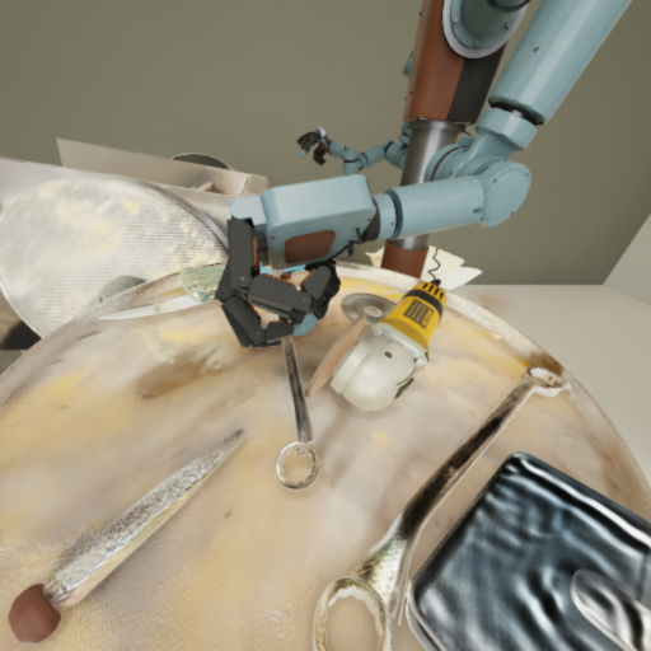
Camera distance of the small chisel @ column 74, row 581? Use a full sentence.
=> The small chisel @ column 74, row 581 lies at roughly 14.9 cm from the camera.
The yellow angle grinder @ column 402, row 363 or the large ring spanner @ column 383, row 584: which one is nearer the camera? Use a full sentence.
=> Looking at the yellow angle grinder @ column 402, row 363 and the large ring spanner @ column 383, row 584, what sits nearer the lens is the large ring spanner.
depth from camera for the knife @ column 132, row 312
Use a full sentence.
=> Measured from the camera, the knife @ column 132, row 312 is 36.7 cm away.
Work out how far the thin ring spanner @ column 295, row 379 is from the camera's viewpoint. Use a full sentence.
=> In camera coordinates, the thin ring spanner @ column 295, row 379 has a depth of 25.9 cm.
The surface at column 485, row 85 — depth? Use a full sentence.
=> Along the camera's viewing axis, the surface at column 485, row 85 is 68.8 cm out.
